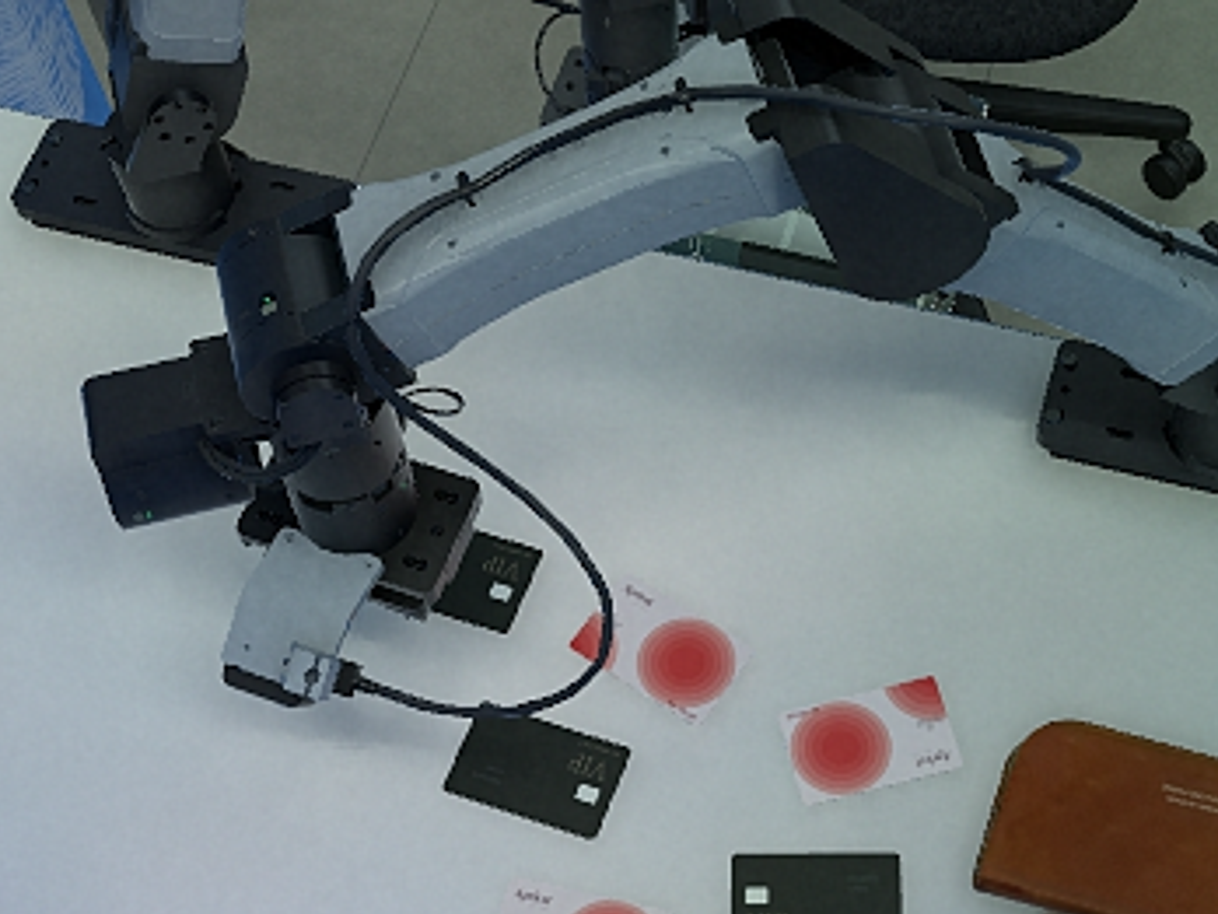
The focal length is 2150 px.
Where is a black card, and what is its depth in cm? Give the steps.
Location: (792, 898)
Endpoints: (732, 903), (902, 903)
Apparent size = 902 - 732 = 170 px
Physical size: about 8.6 cm
Depth = focal length * physical size / apparent size = 2150 * 8.6 / 170 = 108.8 cm
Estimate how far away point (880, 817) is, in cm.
110.6
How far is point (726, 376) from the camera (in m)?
1.229
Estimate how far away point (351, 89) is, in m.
2.283
